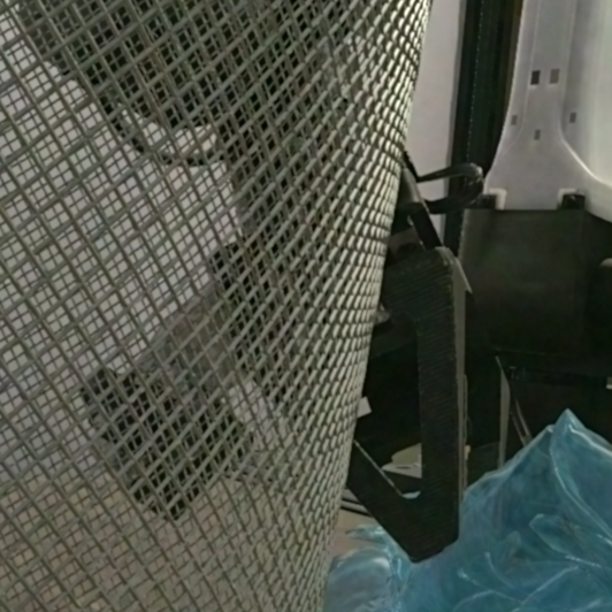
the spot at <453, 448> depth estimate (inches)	11.8
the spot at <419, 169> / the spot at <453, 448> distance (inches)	26.7
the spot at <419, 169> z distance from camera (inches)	37.7
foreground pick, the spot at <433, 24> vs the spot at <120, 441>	spot at <120, 441>
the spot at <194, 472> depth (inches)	5.3
